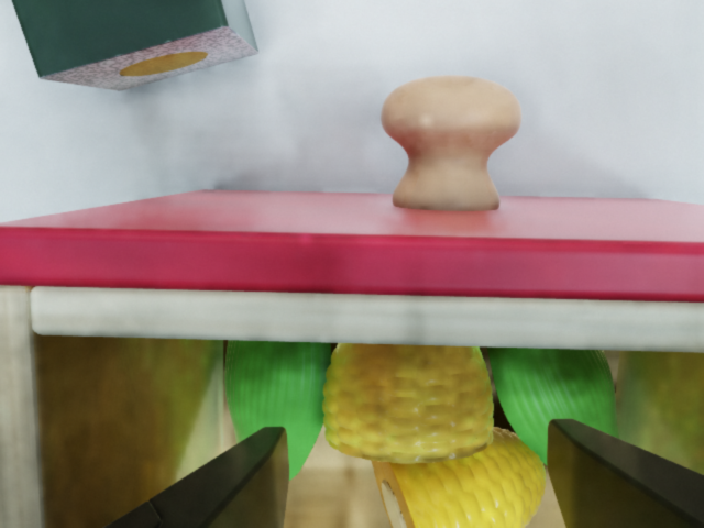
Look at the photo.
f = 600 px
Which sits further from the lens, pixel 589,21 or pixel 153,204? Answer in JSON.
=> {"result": "pixel 589,21"}
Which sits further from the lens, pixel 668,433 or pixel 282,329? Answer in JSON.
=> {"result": "pixel 668,433"}
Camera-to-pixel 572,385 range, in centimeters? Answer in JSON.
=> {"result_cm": 13.7}
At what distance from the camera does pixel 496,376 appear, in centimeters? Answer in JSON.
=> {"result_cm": 13.9}
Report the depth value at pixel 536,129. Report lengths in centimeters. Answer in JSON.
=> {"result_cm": 14.4}
